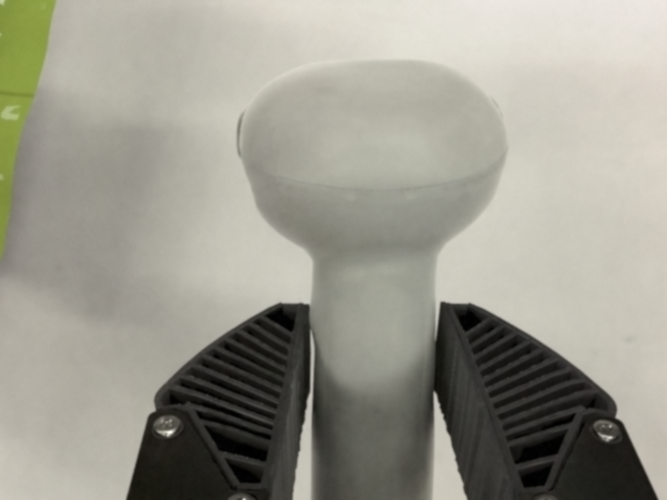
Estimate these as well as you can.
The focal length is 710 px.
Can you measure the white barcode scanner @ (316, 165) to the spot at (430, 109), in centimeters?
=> Looks like 2.7 centimeters.
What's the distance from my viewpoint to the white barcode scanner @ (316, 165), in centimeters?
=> 14.1 centimeters from the camera.
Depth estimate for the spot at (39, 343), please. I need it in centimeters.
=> Roughly 31.0 centimeters.
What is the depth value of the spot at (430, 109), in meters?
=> Estimated at 0.148 meters.
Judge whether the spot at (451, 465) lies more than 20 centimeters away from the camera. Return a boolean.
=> True
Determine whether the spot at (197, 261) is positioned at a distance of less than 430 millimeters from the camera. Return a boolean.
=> True
